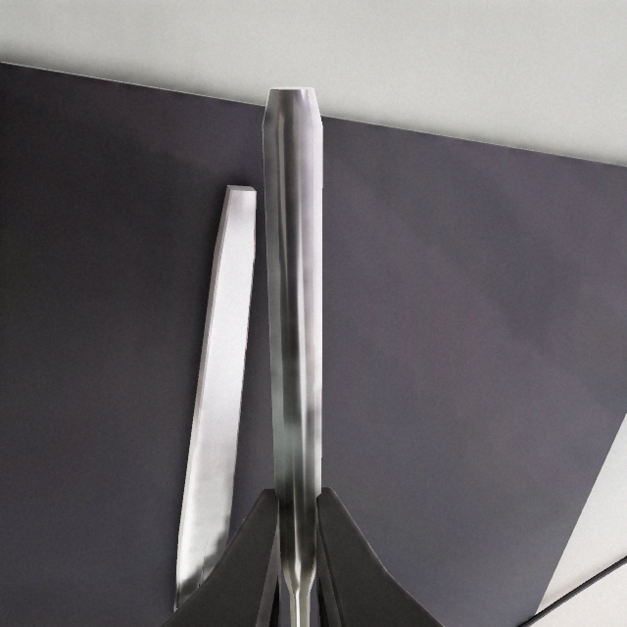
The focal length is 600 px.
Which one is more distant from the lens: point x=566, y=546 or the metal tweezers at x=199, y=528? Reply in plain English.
Given point x=566, y=546 and the metal tweezers at x=199, y=528, the farther one from the lens is point x=566, y=546.
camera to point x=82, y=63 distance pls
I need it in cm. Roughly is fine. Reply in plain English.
The camera sees point x=82, y=63 at a depth of 12 cm.
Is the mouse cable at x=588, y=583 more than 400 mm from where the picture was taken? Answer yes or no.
No
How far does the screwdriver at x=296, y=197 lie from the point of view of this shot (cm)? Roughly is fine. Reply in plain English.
From the viewpoint of this photo, the screwdriver at x=296, y=197 is 8 cm away.
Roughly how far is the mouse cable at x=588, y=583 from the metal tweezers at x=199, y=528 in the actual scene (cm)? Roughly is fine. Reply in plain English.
Going straight from the mouse cable at x=588, y=583 to the metal tweezers at x=199, y=528 covers 18 cm.
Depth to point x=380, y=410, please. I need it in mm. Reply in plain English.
The distance from the camera to point x=380, y=410 is 179 mm.
